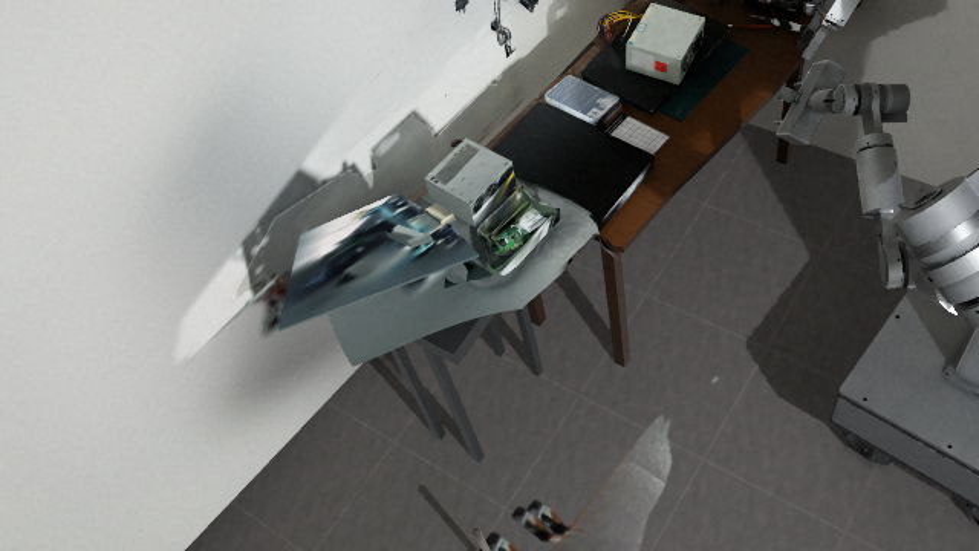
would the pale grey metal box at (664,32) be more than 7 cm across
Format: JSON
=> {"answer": true}
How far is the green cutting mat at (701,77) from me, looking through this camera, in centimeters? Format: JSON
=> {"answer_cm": 241}
